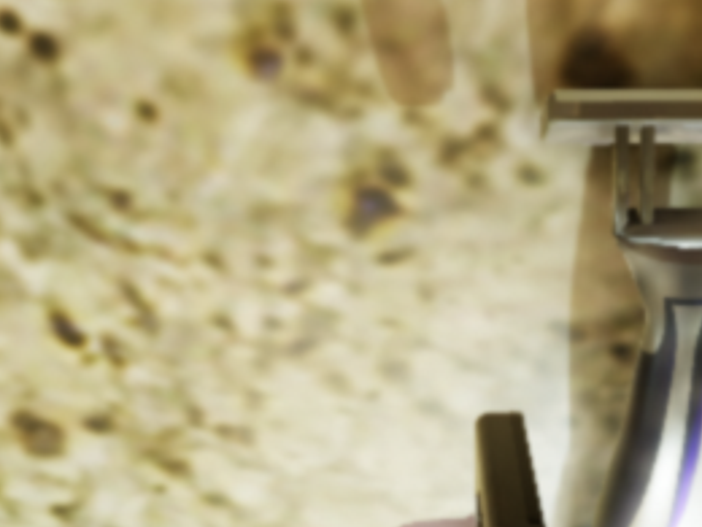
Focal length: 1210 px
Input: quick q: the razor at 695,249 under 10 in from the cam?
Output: yes
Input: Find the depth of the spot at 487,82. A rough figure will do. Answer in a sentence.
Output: The z-distance from the camera to the spot at 487,82 is 6 in.
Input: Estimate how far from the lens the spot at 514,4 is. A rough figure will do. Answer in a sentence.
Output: The depth of the spot at 514,4 is 6 in.
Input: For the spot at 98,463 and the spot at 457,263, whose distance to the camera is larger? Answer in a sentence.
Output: For the spot at 98,463 versus the spot at 457,263, the deeper object is the spot at 98,463.
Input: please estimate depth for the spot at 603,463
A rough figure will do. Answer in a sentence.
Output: From the viewpoint of this photo, the spot at 603,463 is 8 in away.
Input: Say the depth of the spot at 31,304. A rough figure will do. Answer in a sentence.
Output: The range from the camera to the spot at 31,304 is 7 in.
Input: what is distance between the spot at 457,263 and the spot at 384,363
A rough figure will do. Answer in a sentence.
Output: Between the spot at 457,263 and the spot at 384,363, the distance is 1 in.
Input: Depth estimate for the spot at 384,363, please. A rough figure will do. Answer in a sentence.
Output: The picture puts the spot at 384,363 at a depth of 8 in.
